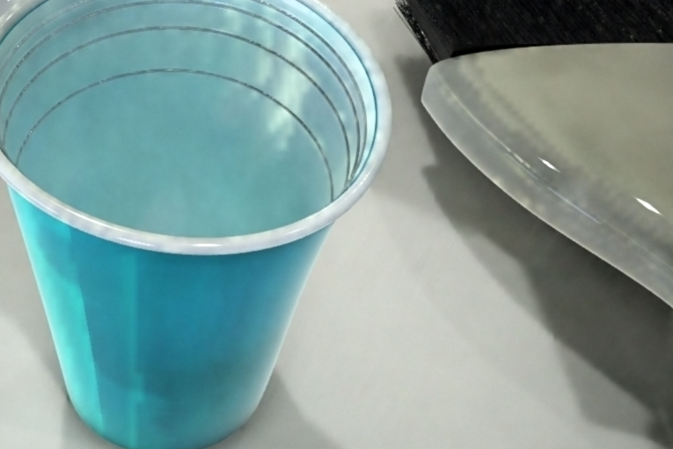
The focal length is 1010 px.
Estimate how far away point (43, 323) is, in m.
0.326
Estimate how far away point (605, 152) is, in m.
0.333
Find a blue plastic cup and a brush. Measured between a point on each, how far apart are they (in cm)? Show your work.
Blue plastic cup: pixel (157, 150), depth ≈ 29.3 cm
Brush: pixel (583, 141), depth ≈ 33.5 cm
Gap in the image plane ≈ 13.6 cm
Depth gap = 33.5 − 29.3 = 4.2 cm
Total distance = √(gap in the image plane² + depth gap²) = √(13.6² + 4.2²) = 14.2 cm
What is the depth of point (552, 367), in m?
0.343
